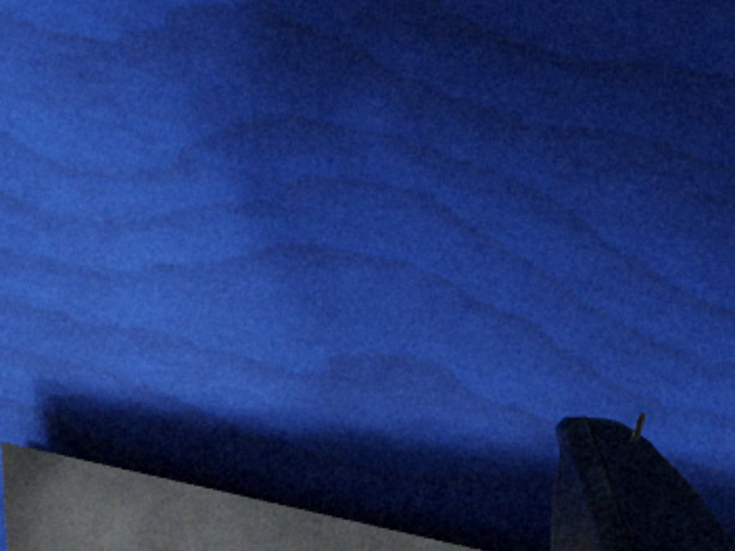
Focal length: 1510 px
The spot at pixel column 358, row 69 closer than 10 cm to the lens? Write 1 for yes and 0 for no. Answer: 0
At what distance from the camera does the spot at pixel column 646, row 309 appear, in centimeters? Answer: Close to 14 cm.
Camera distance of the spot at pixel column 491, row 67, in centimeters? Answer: I'd estimate 14 cm.
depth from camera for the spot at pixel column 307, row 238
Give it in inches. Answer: 6 in from the camera.
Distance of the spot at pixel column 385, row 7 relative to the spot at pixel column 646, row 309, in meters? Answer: They're about 0.04 m apart.
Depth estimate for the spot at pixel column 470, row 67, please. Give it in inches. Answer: Its depth is about 5 in.
